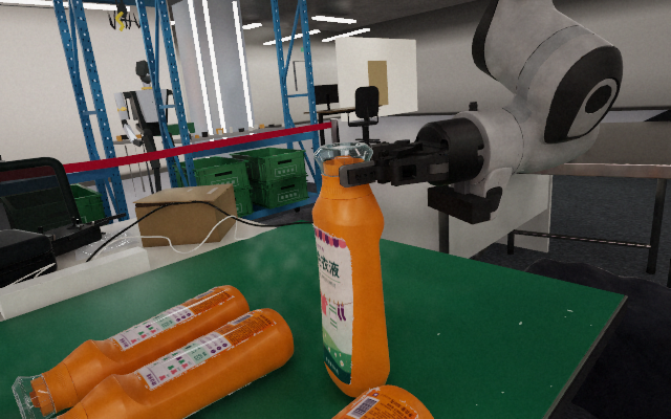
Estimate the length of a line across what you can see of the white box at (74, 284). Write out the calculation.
True size ≈ 6.2 cm
Edge pixels: (68, 267), (78, 295)
Size in the image = √((78 − 68)² + (295 − 267)²) = 30 px
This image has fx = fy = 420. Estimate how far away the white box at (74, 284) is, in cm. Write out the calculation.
Depth = focal length × true size / size in the image = 420 × 6.2 / 30 = 86.8 cm
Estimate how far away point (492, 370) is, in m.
0.53
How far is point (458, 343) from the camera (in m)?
0.59
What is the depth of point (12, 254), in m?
0.90
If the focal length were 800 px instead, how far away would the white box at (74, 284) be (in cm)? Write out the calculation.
Depth = focal length × true size / size in the image = 800 × 6.2 / 30 = 165.3 cm
